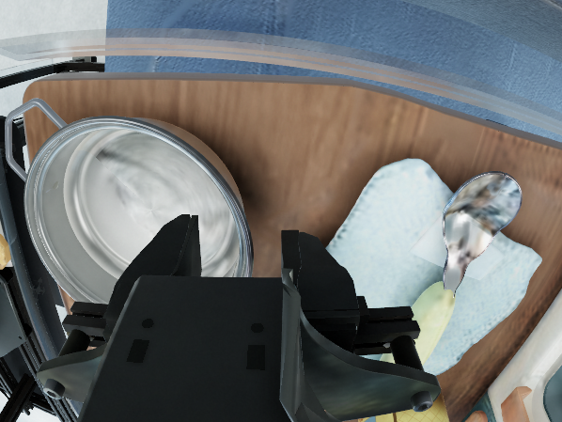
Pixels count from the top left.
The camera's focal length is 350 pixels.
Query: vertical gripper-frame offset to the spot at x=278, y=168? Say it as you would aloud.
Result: Twenty-three millimetres up.
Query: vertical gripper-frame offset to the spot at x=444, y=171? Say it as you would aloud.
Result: Twenty-six millimetres up.
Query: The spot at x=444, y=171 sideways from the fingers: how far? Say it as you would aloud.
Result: Eighty-four millimetres right.
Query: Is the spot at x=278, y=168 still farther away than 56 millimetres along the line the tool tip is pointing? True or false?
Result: False.
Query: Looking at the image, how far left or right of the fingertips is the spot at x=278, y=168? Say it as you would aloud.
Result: Fifteen millimetres right.
